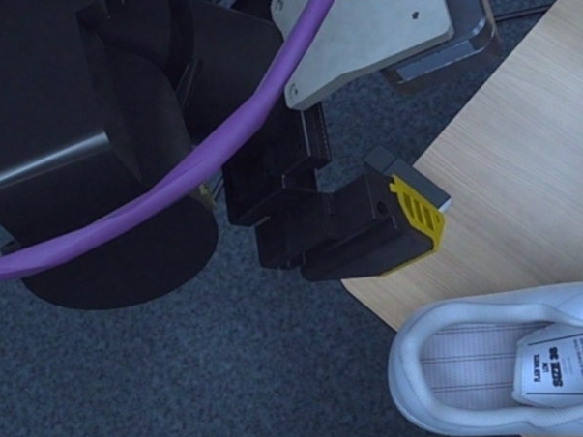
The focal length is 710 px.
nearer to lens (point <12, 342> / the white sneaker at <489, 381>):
the white sneaker at <489, 381>
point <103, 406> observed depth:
1137 millimetres
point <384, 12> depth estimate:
248 millimetres
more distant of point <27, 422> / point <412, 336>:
point <27, 422>
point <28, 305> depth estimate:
1211 millimetres
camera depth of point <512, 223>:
506 millimetres
